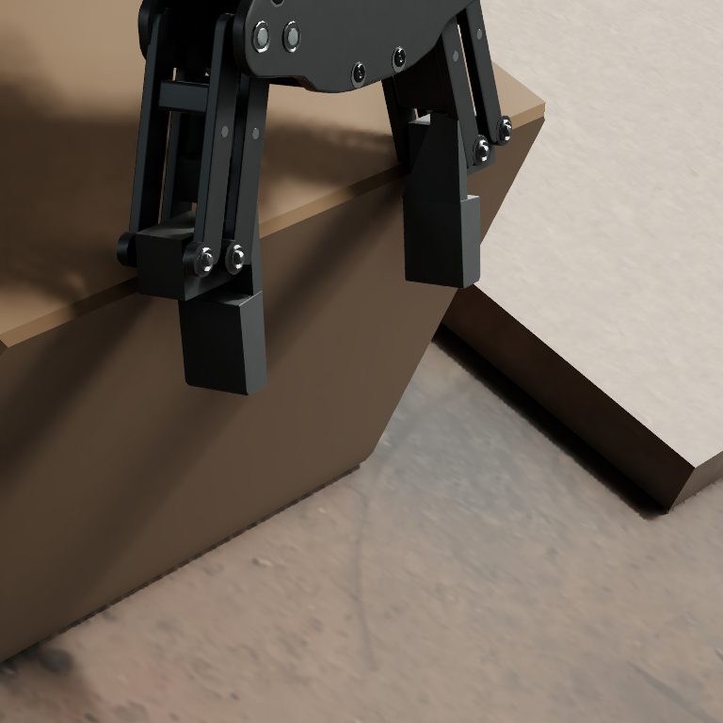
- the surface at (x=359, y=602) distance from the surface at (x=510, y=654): 4.0 cm
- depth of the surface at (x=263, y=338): 57.5 cm
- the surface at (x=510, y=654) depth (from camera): 71.2 cm
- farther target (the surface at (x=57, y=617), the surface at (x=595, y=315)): the surface at (x=595, y=315)
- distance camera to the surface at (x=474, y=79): 62.8 cm
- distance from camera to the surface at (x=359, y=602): 70.5 cm
